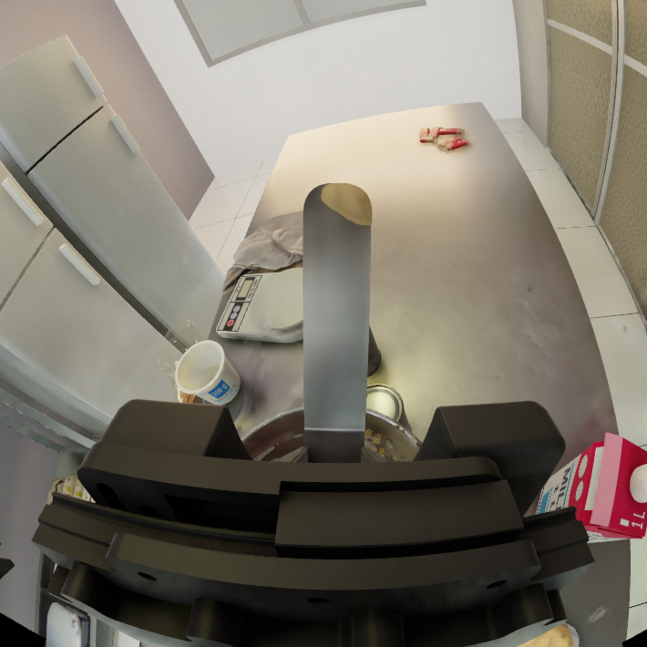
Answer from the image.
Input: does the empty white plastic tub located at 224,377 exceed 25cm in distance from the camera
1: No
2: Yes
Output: 2
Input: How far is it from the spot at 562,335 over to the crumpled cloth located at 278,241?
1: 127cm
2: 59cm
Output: 2
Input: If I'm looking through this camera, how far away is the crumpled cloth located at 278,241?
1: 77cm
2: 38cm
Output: 1
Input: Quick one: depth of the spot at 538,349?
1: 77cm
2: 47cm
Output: 2
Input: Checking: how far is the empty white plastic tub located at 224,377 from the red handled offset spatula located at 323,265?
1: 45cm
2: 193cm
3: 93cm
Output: 1
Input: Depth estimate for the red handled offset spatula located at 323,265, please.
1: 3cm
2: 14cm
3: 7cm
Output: 2
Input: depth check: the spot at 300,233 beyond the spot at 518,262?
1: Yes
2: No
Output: 1
